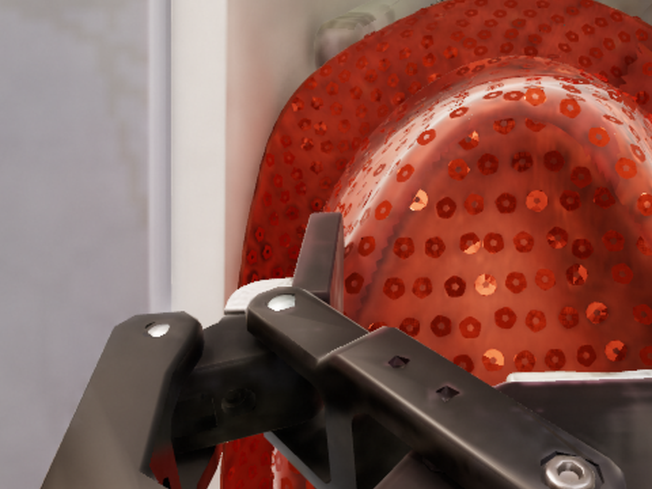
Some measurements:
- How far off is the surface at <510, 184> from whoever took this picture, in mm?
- The surface at <510, 184> sits about 151 mm away.
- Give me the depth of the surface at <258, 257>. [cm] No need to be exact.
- Looks like 24 cm.
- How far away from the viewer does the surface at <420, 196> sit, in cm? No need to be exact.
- 15 cm or so.
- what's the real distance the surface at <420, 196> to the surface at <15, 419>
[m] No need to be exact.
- It's about 0.18 m.
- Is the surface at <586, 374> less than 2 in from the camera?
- no
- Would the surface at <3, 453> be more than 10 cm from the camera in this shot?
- yes
